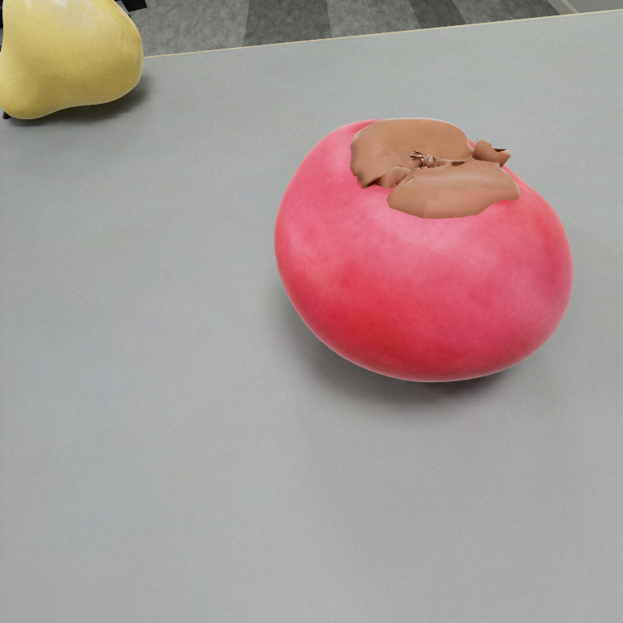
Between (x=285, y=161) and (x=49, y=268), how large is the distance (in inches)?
4.71

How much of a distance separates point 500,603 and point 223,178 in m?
0.201

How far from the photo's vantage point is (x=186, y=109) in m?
0.274

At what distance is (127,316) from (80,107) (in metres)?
0.181

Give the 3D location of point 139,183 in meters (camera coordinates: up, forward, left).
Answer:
(0.064, 0.231, 0.086)

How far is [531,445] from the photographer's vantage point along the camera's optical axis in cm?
13.6

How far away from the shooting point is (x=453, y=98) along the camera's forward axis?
25.9 cm

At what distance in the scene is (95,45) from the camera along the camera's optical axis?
0.237m

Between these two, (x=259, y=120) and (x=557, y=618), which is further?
(x=259, y=120)

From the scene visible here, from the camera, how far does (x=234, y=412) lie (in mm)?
150

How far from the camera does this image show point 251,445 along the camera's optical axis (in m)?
0.142

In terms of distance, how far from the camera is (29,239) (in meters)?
0.211

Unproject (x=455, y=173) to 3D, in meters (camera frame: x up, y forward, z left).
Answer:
(0.034, 0.115, -0.036)

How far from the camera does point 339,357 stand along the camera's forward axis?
0.524ft

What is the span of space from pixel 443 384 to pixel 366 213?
7.1cm

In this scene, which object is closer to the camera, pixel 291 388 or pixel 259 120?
pixel 291 388

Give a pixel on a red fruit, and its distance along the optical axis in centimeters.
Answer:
(459, 243), 9.9 centimeters

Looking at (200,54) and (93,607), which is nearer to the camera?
(93,607)
